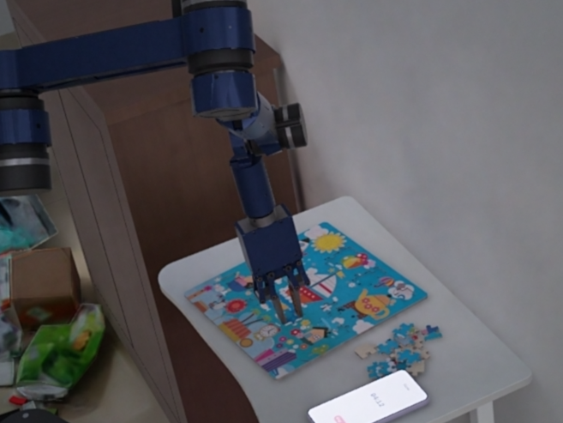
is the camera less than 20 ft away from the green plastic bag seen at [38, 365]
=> yes
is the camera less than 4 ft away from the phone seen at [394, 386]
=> no
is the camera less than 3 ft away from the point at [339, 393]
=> no
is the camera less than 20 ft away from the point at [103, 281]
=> yes
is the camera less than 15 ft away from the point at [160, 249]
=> yes
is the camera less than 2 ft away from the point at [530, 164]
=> no
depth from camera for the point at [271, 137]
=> 5.4 ft
